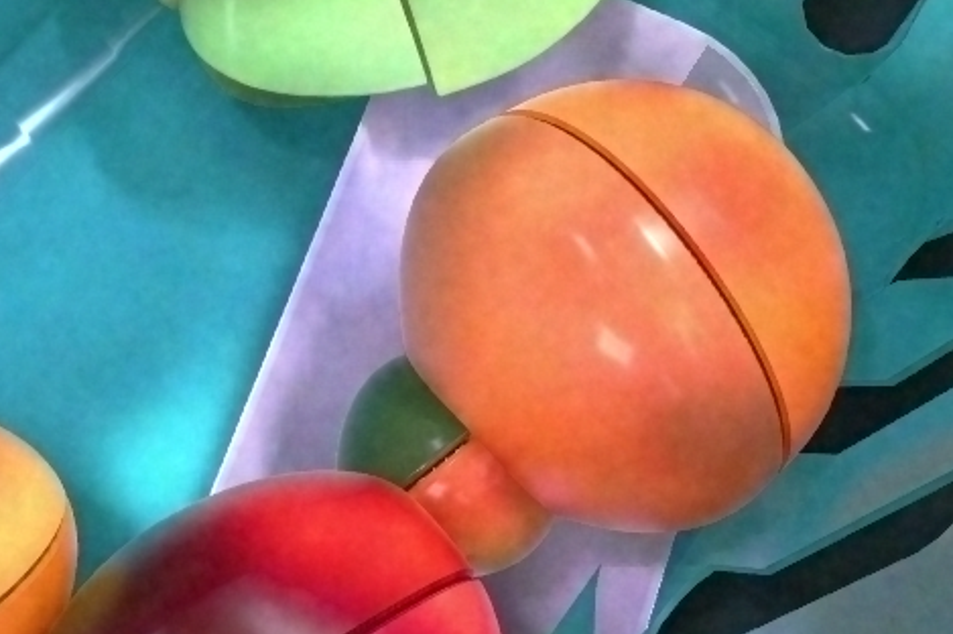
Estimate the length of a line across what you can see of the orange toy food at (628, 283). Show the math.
Actual size: about 5.6 cm
Edge pixels: (552, 526), (690, 87)
Size in pixels = sqrt((690 - 552)^2 + (526 - 87)^2) = 460 px
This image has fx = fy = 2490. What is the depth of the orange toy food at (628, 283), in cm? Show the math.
Distance from the camera = focal length * actual size / size in pixels = 2490 * 5.6 / 460 = 30.3 cm
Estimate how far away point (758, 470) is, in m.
0.296
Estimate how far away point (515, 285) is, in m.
0.287
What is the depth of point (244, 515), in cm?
27.0
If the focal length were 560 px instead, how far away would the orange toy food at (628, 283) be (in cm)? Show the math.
Distance from the camera = focal length * actual size / size in pixels = 560 * 5.6 / 460 = 6.8 cm
